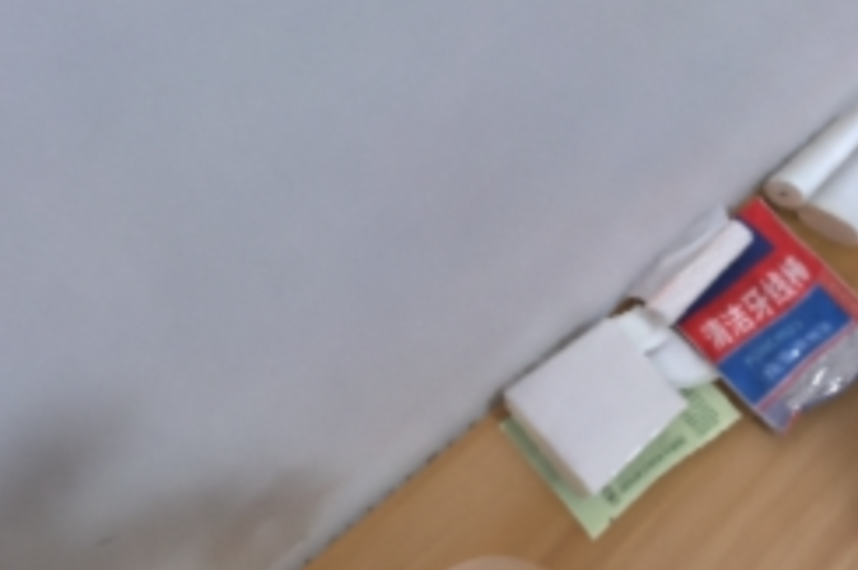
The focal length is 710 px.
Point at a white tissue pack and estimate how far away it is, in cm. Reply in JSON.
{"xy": [618, 396], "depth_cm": 47.7}
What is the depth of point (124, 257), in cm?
15.7
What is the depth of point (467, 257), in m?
0.289
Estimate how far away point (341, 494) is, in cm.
41.7
